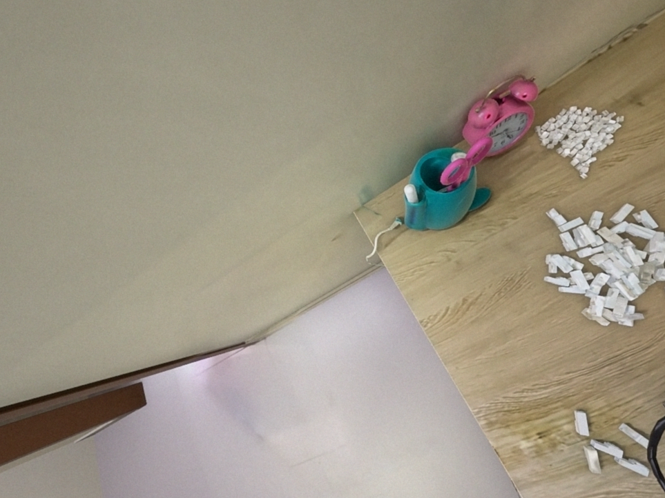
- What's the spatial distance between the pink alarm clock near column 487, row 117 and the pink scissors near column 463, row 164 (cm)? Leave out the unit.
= 13.6
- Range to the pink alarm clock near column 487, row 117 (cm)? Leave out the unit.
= 33.0
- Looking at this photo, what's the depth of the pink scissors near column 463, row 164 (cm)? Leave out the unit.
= 25.7
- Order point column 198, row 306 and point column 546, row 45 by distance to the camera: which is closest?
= point column 546, row 45
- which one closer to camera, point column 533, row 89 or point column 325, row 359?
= point column 533, row 89
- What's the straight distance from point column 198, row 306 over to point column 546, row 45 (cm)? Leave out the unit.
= 71.7
